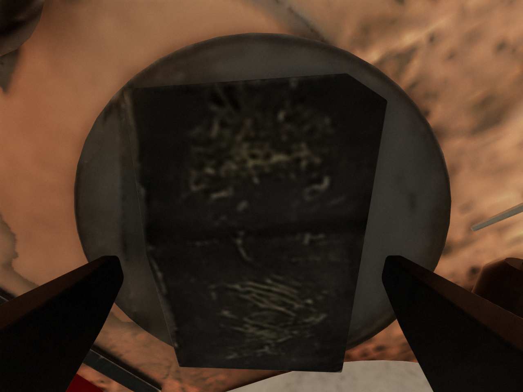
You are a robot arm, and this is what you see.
the black metal strip distance from fingertips	11.1 cm
tool tip to the surface at (117, 102)	6.6 cm
Cam-frame end effector up/down to face the surface at (434, 220)	Up
viewer distance to the surface at (434, 220)	8.4 cm
